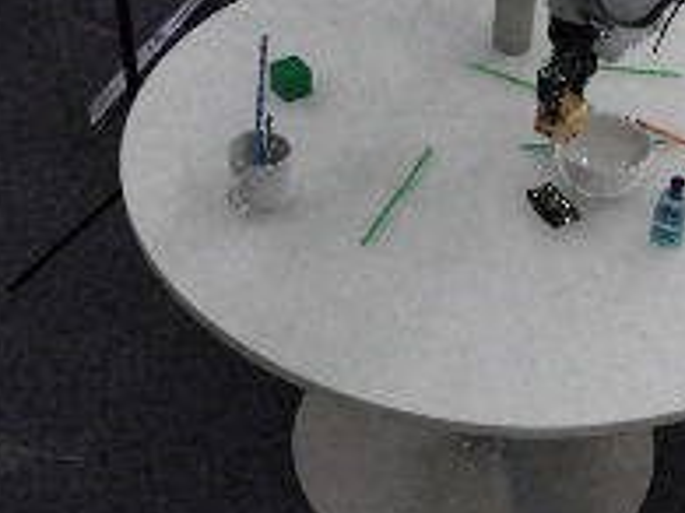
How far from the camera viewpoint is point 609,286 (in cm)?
186.9

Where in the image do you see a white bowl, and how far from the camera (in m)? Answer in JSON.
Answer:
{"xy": [623, 142], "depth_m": 2.051}

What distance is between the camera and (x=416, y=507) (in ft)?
8.121

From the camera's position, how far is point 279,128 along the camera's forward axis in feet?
7.024

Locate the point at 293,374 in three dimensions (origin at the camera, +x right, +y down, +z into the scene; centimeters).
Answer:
(-6.0, 15.4, 175.4)

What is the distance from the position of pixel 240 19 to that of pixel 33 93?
1231mm

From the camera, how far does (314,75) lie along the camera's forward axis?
2249 mm

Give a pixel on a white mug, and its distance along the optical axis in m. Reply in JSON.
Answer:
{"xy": [251, 180], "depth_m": 1.926}

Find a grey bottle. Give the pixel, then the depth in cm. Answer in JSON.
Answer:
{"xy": [507, 1], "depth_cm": 222.8}

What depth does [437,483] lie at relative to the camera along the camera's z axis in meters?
2.517

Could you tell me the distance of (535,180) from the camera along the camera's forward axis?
204.7cm

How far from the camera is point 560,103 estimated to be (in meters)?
1.853

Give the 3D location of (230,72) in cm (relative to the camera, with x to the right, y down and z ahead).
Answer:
(-17.5, -30.1, 225.3)

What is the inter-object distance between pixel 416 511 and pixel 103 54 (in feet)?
5.465

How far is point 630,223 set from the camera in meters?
1.973
